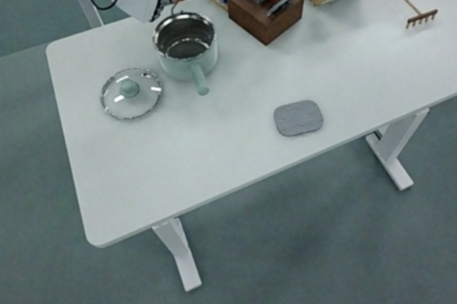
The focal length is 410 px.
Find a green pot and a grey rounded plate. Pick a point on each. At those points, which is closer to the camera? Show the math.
Green pot: pixel (188, 48), depth ≈ 110.7 cm
Grey rounded plate: pixel (306, 122), depth ≈ 97.7 cm
Depths: 97.7 < 110.7
Closer: grey rounded plate
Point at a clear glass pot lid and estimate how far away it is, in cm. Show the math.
Location: (124, 90)
Edges: (100, 93), (161, 93)
Size in the image = 161 - 100 = 61 px
Actual size ≈ 15.4 cm
Depth = focal length * actual size / size in the image = 410 * 15.4 / 61 = 103.5 cm
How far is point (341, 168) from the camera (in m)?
1.82
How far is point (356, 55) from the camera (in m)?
1.09
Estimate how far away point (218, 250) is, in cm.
164.1
